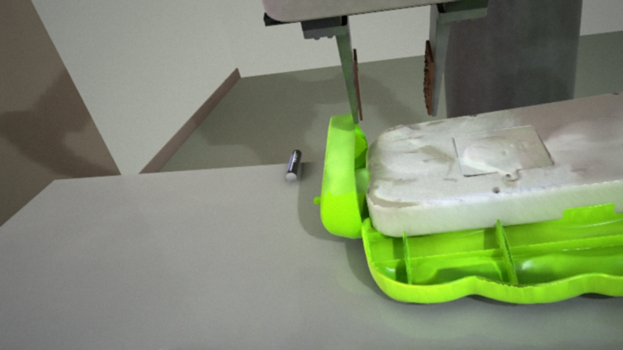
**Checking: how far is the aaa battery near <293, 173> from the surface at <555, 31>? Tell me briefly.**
They're about 0.325 metres apart.

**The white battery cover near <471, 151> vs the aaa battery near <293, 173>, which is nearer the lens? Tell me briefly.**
Pretty sure it's the white battery cover.

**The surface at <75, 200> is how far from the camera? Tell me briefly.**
0.495 metres, roughly.

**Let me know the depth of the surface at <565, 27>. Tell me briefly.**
Close to 0.498 metres.

